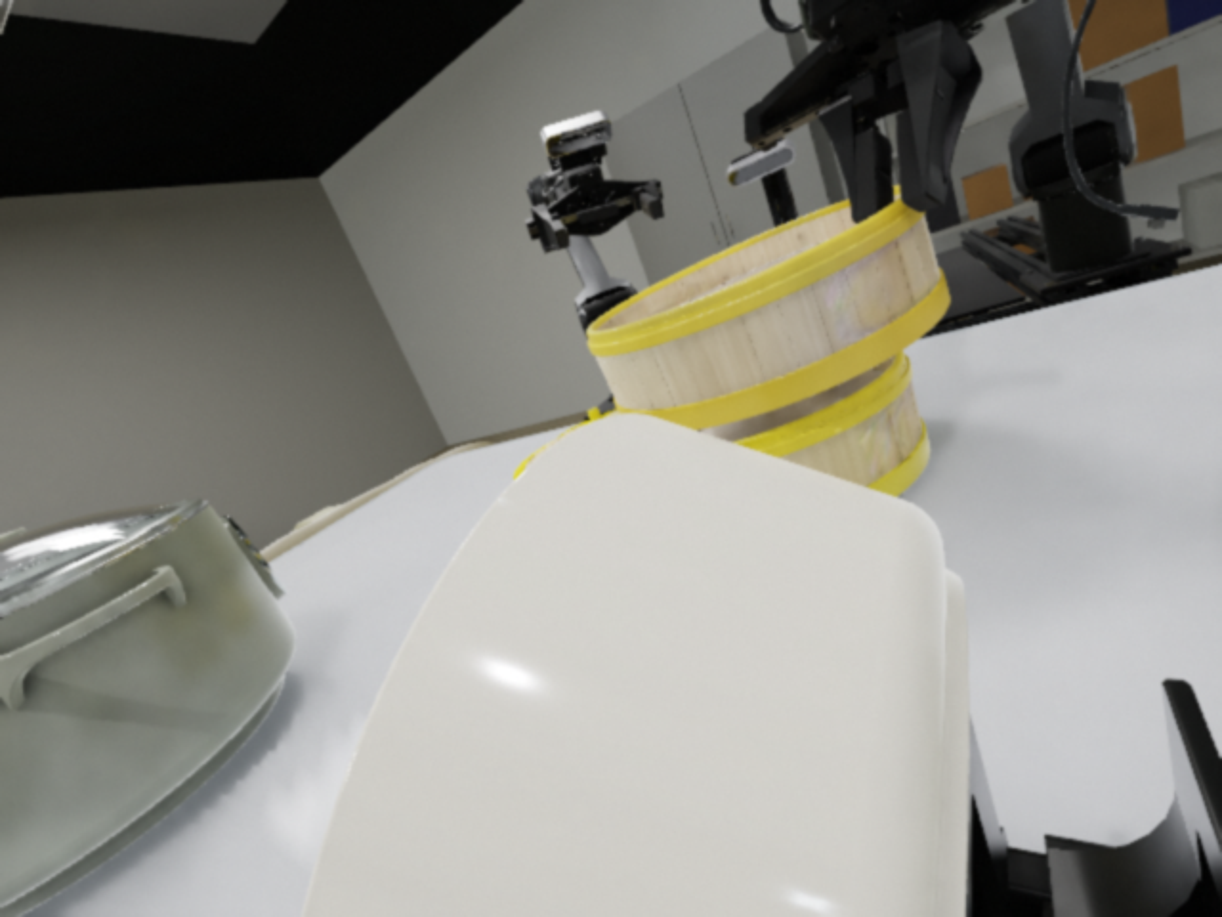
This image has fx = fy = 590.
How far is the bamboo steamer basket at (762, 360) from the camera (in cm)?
31.2
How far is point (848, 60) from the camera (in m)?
0.30
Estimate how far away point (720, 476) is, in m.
0.07
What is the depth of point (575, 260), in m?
0.97
